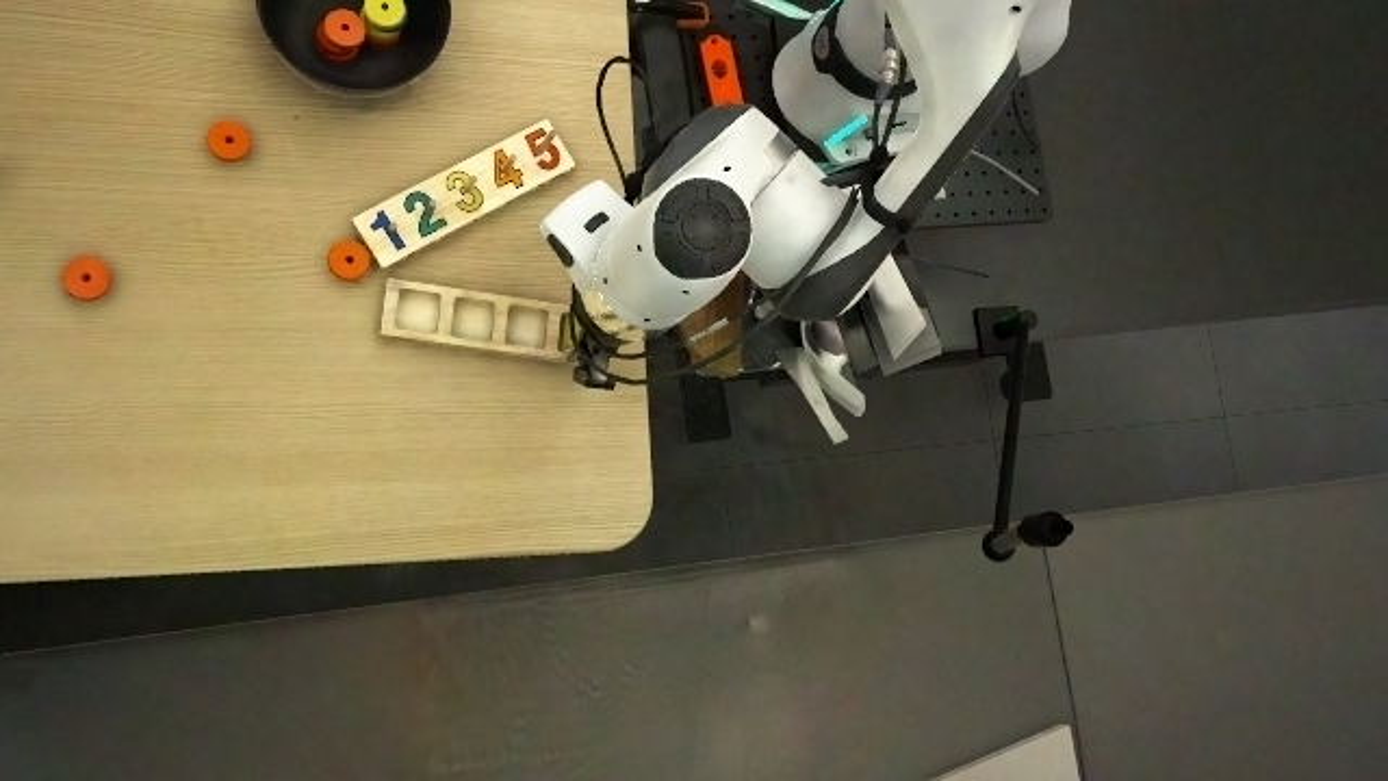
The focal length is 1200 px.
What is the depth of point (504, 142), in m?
1.154
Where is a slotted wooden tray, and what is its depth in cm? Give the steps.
Pixel: (439, 324)
Edge pixels: (384, 307), (563, 333)
Size in pixels = √((563 - 384)² + (333 - 307)²) = 181 px
Physical size ≈ 16.7 cm
Depth = focal length · physical size / size in pixels = 1200 · 16.7 / 181 = 110.7 cm
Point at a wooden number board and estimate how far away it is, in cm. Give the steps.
Pixel: (482, 194)
Edge pixels: (365, 245), (563, 143)
Size in pixels = √((563 - 365)² + (245 - 143)²) = 223 px
Physical size ≈ 21.8 cm
Depth = focal length · physical size / size in pixels = 1200 · 21.8 / 223 = 117.3 cm
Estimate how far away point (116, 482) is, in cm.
100.7
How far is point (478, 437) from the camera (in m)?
1.113
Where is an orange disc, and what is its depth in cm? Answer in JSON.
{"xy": [96, 285], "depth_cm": 101.8}
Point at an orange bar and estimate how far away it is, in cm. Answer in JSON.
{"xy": [714, 55], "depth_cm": 136.9}
